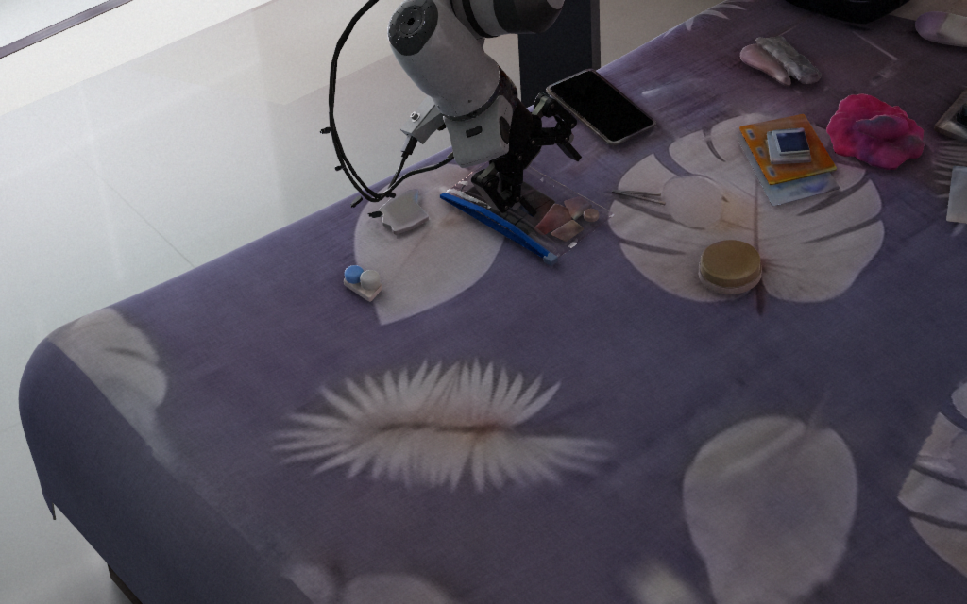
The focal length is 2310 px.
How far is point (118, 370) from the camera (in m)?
2.76
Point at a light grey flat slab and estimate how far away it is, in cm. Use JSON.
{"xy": [397, 219], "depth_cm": 294.4}
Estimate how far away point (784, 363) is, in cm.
272.8
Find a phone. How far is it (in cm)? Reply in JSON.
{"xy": [613, 114], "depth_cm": 308.3}
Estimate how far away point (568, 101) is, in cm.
311.3
